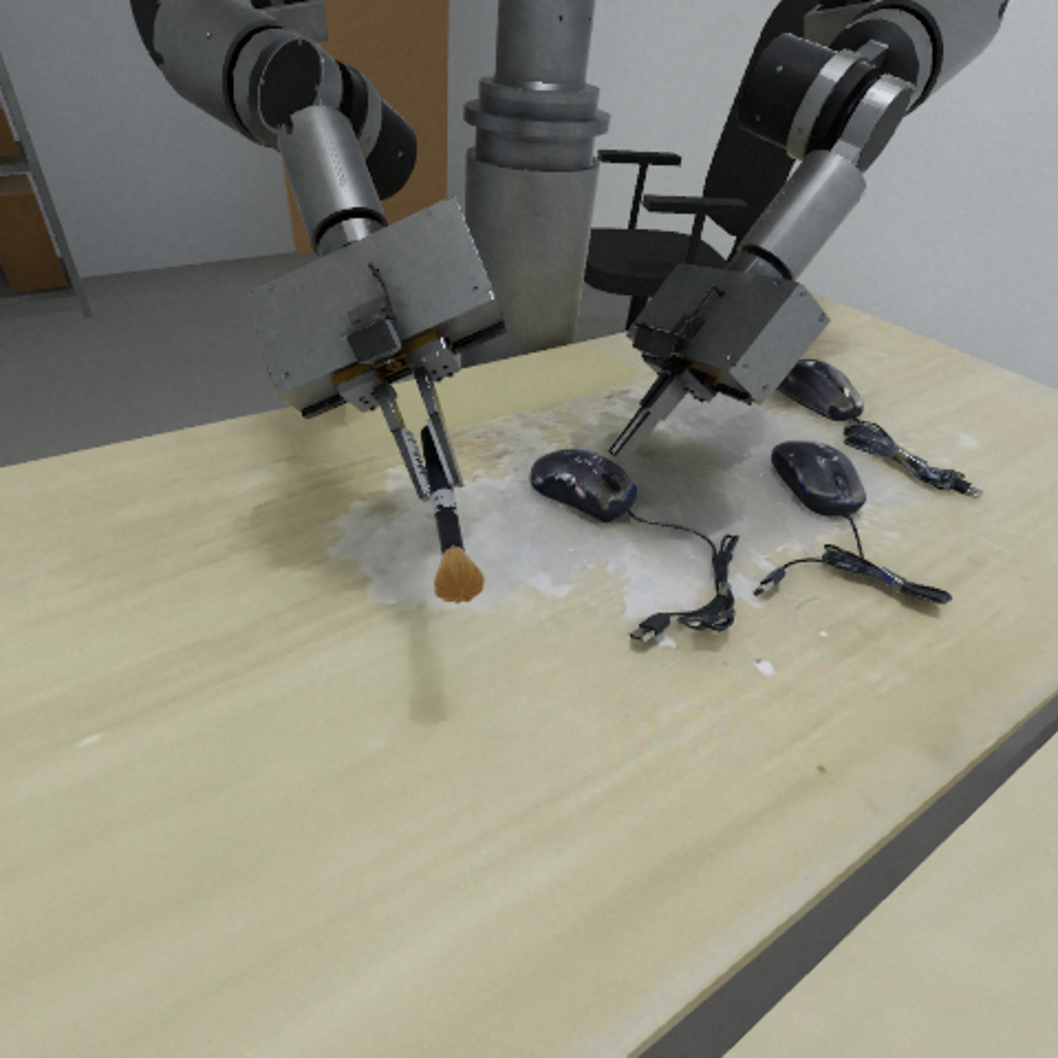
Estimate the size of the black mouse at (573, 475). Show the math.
Real span: about 9.5 cm
Endpoints: (537, 459), (634, 503)
Span in pixels = sqrt((634 - 537)^2 + (503 - 459)^2) = 107 px
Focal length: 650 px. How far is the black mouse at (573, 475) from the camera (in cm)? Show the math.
Depth = focal length * real span / span in pixels = 650 * 9.5 / 107 = 57.7 cm
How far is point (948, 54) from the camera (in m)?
0.49
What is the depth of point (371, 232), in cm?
40.4
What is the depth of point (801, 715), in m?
0.42
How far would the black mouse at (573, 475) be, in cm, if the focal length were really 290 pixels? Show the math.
Depth = focal length * real span / span in pixels = 290 * 9.5 / 107 = 25.7 cm
